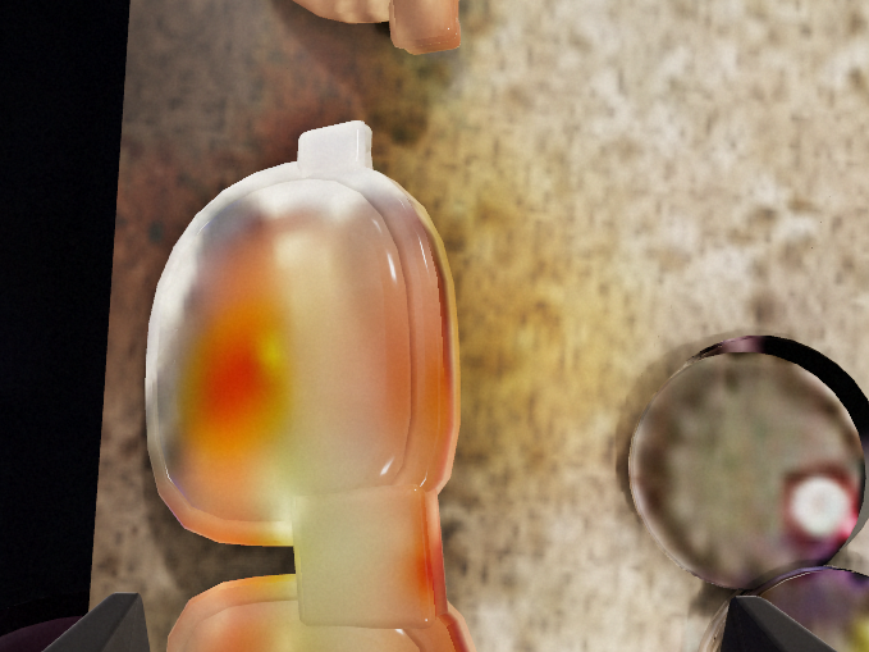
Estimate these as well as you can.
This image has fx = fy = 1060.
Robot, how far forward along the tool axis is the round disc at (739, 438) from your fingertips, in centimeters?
Around 6.2 centimeters
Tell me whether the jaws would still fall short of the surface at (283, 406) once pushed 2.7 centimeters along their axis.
Yes
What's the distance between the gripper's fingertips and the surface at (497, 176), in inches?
Around 3.6 inches
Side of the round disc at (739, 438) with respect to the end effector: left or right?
Right
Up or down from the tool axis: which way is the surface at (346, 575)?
Down
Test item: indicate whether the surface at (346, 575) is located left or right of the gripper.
Left
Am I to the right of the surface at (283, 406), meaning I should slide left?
Yes
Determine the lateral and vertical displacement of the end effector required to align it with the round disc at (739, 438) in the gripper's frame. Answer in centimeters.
5.1 centimeters right, then 1.6 centimeters down
